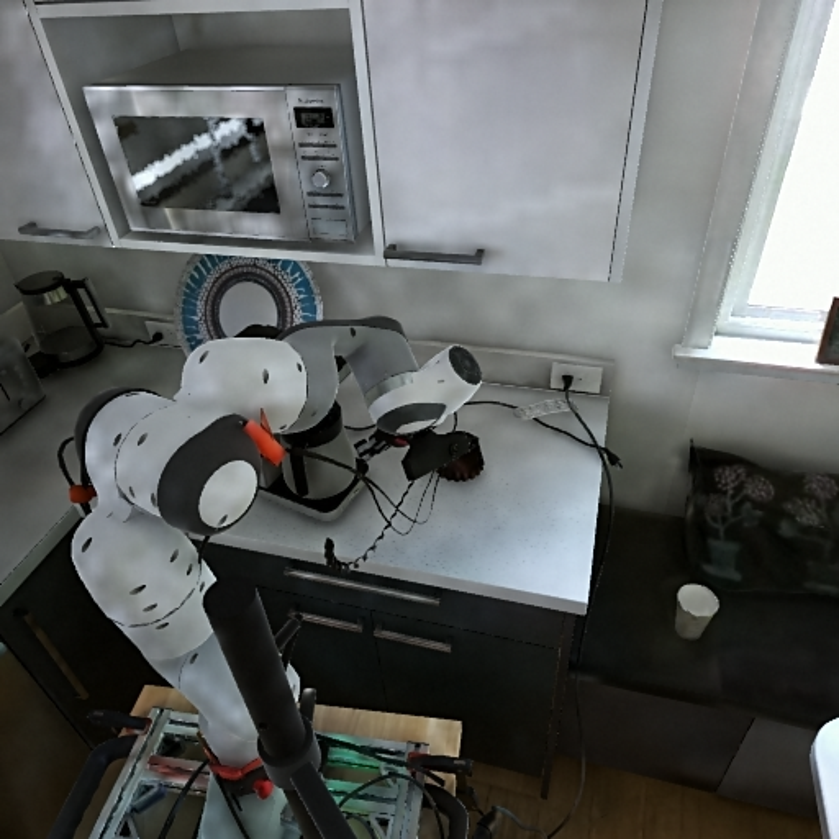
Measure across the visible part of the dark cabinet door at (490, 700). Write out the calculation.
Actual size ≈ 40.5 cm
Opposite edges: (383, 678), (550, 713)
Apparent size = √((550 − 383)² + (713 − 678)²) = 171 px
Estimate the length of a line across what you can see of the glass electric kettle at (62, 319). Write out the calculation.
Actual size ≈ 27.4 cm
Opposite edges: (45, 270), (78, 365)
Apparent size = √((78 − 45)² + (365 − 270)²) = 101 px
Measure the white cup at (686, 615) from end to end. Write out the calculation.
Actual size ≈ 12.6 cm
Opposite edges: (676, 632), (706, 588)
Apparent size = √((706 − 676)² + (632 − 588)²) = 53 px
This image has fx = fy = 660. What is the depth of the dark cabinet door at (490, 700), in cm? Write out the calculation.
Distance from the camera = focal length × actual size ÷ apparent size = 660 × 40.5 ÷ 171 = 156.3 cm
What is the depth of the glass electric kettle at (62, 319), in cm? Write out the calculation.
Distance from the camera = focal length × actual size ÷ apparent size = 660 × 27.4 ÷ 101 = 179.0 cm
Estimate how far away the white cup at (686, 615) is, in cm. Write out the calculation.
Distance from the camera = focal length × actual size ÷ apparent size = 660 × 12.6 ÷ 53 = 156.9 cm
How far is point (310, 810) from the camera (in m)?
0.436
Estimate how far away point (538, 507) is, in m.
1.383
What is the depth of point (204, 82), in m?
1.121
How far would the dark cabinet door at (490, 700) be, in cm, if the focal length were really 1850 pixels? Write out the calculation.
Distance from the camera = focal length × actual size ÷ apparent size = 1850 × 40.5 ÷ 171 = 438.2 cm
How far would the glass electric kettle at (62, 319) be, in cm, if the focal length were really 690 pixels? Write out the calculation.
Distance from the camera = focal length × actual size ÷ apparent size = 690 × 27.4 ÷ 101 = 187.2 cm
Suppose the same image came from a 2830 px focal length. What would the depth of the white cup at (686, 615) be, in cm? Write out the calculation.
Distance from the camera = focal length × actual size ÷ apparent size = 2830 × 12.6 ÷ 53 = 672.8 cm
